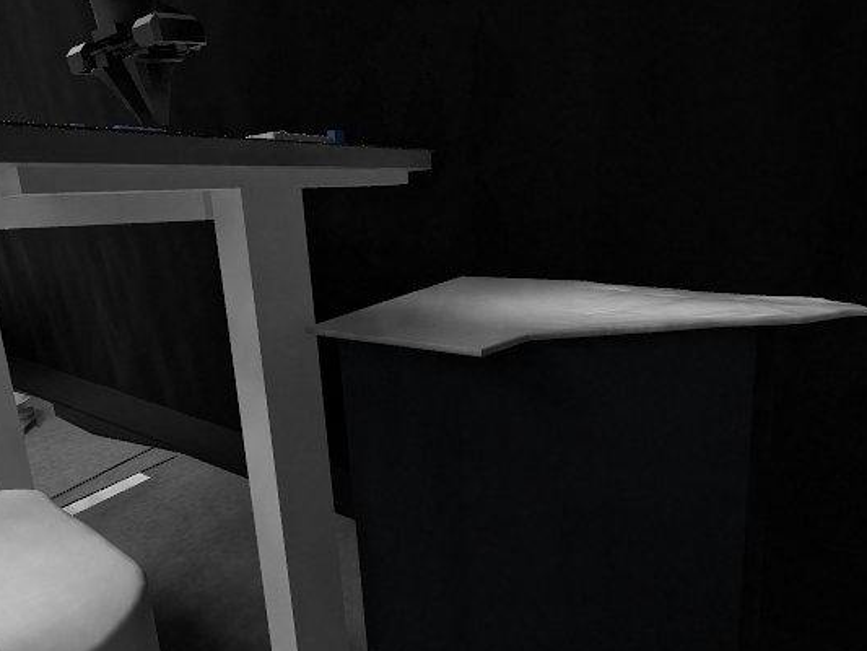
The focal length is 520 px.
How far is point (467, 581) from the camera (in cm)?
55.5
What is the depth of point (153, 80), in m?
0.576
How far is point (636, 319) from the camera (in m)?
0.522
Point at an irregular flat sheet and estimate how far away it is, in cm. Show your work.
Position in the image: (586, 311)
Endpoints: (340, 316), (847, 316)
Apparent span = 847 - 340 = 507 px
Physical span ≈ 52.5 cm
Distance = focal length × physical span / apparent span = 520 × 52.5 / 507 = 53.8 cm
